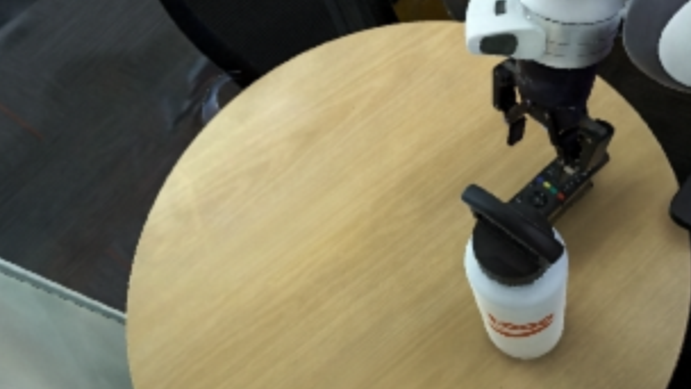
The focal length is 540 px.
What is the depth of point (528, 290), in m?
0.451
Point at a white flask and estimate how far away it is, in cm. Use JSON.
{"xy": [517, 333], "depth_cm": 52.4}
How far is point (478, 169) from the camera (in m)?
0.763
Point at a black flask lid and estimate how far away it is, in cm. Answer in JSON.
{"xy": [514, 255], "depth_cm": 43.8}
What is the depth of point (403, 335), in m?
0.659
